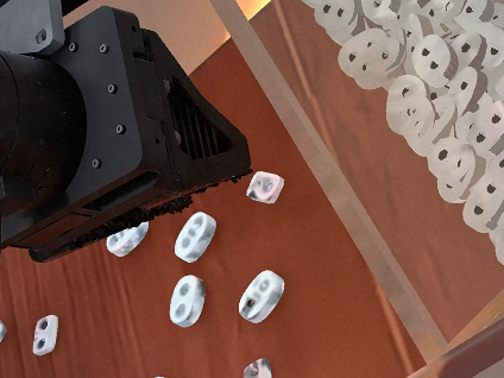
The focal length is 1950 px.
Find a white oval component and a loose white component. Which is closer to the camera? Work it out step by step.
White oval component: pixel (483, 138), depth: about 68.6 cm
Loose white component: pixel (265, 189), depth: about 83.2 cm
Compare the depths: 68.6 < 83.2
Closer: white oval component
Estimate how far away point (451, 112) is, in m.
0.70
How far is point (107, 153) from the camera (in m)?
0.70
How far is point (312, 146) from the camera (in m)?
0.65
